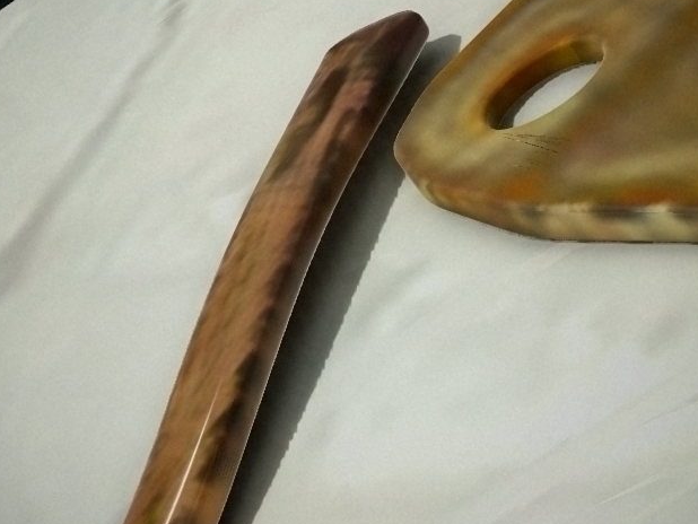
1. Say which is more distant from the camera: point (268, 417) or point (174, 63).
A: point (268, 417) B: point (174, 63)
B
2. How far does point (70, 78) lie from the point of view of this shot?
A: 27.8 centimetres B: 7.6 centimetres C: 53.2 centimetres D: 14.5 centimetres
C
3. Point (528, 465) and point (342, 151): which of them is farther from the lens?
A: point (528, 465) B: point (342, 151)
B
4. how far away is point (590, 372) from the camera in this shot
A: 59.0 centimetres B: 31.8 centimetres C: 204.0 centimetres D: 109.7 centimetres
B
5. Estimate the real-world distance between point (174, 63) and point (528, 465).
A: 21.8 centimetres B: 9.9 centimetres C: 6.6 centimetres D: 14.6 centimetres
A
